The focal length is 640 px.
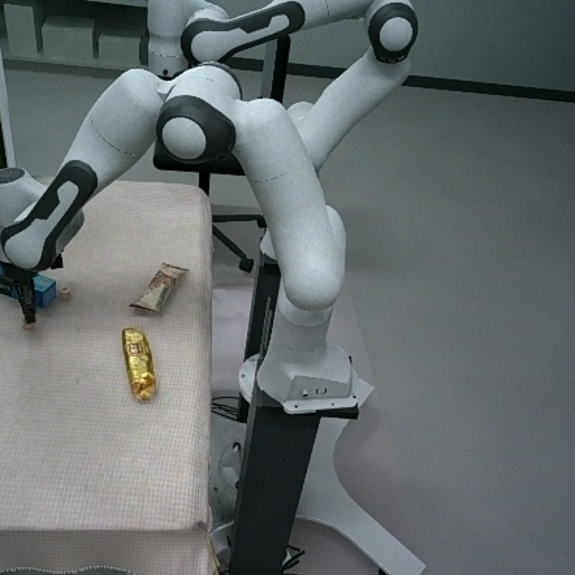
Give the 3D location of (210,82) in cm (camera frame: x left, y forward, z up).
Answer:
(11.9, 98.9, 31.6)

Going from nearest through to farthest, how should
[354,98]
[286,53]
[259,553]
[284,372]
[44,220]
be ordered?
[44,220] → [284,372] → [354,98] → [259,553] → [286,53]

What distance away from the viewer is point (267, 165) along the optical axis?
101.2 cm

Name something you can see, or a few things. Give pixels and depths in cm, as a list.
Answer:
- beige-brown snack packet (158, 290): 152.9 cm
- golden snack packet (138, 350): 133.6 cm

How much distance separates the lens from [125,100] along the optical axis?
0.992 metres

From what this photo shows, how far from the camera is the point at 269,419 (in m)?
1.349

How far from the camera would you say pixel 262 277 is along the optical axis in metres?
1.742

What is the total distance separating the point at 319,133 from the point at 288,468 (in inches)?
30.44

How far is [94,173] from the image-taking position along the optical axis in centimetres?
104.8

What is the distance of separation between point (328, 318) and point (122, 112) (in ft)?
1.717

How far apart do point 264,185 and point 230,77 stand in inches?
7.36

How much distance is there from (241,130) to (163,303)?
0.636 metres

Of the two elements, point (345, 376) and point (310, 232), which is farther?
point (345, 376)

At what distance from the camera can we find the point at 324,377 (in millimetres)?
1290

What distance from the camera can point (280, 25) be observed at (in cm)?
131.2

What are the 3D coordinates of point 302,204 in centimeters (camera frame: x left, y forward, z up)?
(-2.5, 105.4, 13.6)

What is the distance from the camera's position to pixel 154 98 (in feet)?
3.278

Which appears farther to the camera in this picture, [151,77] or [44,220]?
[44,220]
